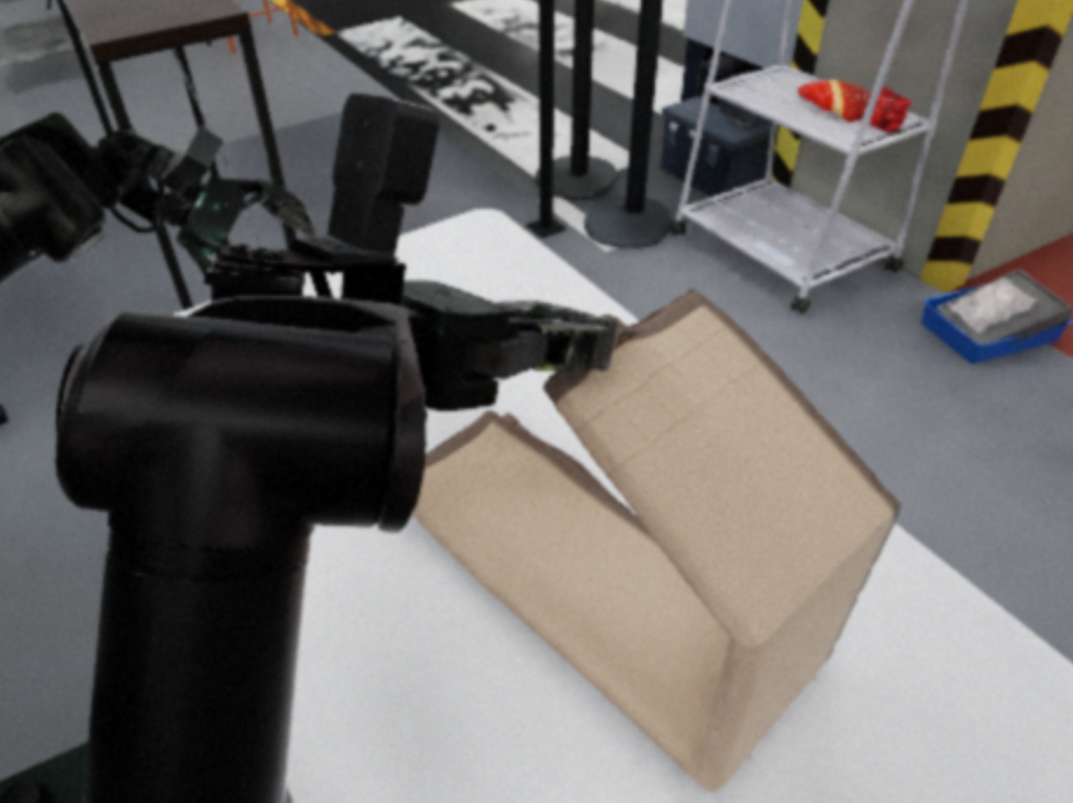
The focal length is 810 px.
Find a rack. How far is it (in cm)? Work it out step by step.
Pixel: (820, 245)
Edges: (704, 89), (929, 146)
Apparent span = sqrt((929 - 704)^2 + (146 - 89)^2) = 232 px
Real span ≈ 61.8 cm
Depth = focal length * real span / apparent span = 810 * 61.8 / 232 = 215.8 cm
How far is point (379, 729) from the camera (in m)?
0.668
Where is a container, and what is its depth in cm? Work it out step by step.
Pixel: (987, 325)
Edges: (986, 284), (1008, 354)
Apparent span = sqrt((1008 - 986)^2 + (354 - 284)^2) = 73 px
Real span ≈ 19.3 cm
Depth = focal length * real span / apparent span = 810 * 19.3 / 73 = 214.2 cm
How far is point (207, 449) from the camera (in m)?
0.276
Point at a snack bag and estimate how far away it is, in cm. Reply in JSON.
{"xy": [848, 104], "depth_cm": 214.7}
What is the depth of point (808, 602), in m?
0.498
